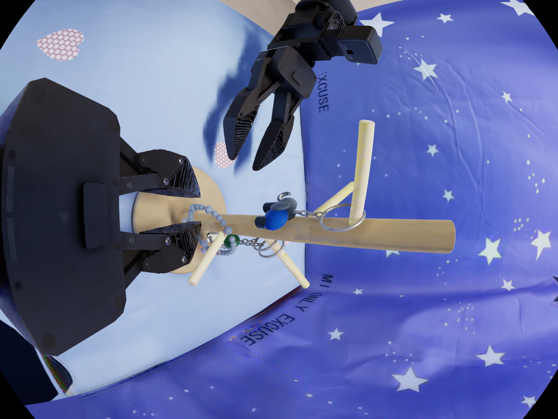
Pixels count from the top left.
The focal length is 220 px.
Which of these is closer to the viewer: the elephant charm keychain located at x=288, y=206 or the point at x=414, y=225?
the point at x=414, y=225

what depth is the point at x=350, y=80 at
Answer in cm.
39.7 cm

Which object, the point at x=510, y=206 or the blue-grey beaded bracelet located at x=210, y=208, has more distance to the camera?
the point at x=510, y=206

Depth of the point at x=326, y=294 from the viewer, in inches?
17.4 in

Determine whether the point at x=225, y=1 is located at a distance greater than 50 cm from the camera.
yes

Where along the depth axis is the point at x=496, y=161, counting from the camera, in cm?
23.4 cm

